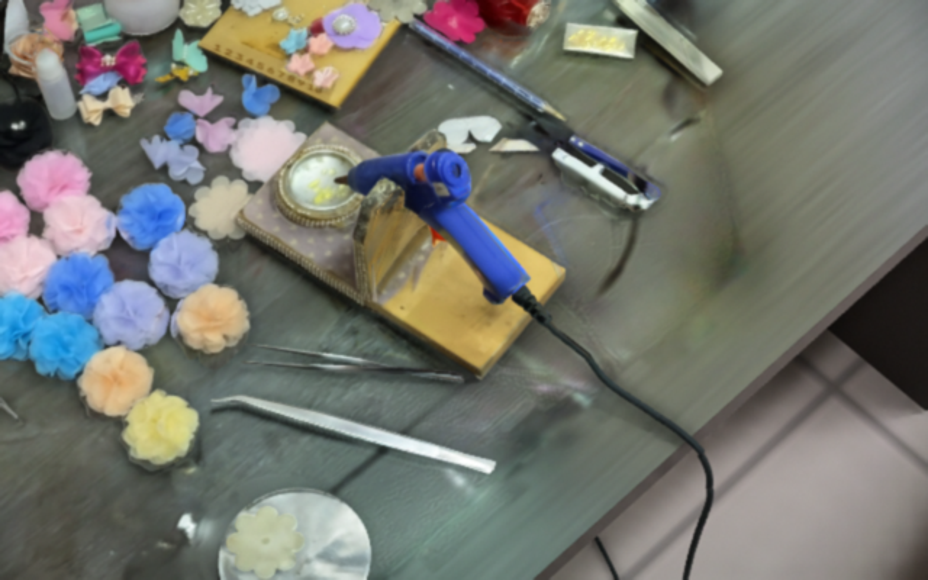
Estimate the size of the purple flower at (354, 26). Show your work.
Actual span ≈ 4.3 cm
Endpoints: (330, 39), (378, 15)
Span in pixels = √((378 − 330)² + (39 − 15)²) = 54 px
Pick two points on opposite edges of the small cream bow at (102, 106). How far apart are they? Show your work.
Actual span ≈ 4.9 cm
Endpoints: (80, 113), (144, 95)
Span in pixels = √((144 − 80)² + (113 − 95)²) = 66 px
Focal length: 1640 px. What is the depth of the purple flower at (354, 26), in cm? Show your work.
Distance = focal length × actual span / span in pixels = 1640 × 4.3 / 54 = 130.6 cm
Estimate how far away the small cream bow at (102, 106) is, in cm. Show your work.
Distance = focal length × actual span / span in pixels = 1640 × 4.9 / 66 = 121.8 cm
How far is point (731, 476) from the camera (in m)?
1.897
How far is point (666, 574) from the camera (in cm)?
183.5
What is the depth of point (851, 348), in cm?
198.0
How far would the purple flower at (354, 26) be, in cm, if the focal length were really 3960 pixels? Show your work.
Distance = focal length × actual span / span in pixels = 3960 × 4.3 / 54 = 315.3 cm
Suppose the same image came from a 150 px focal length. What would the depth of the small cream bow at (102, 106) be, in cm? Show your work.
Distance = focal length × actual span / span in pixels = 150 × 4.9 / 66 = 11.1 cm
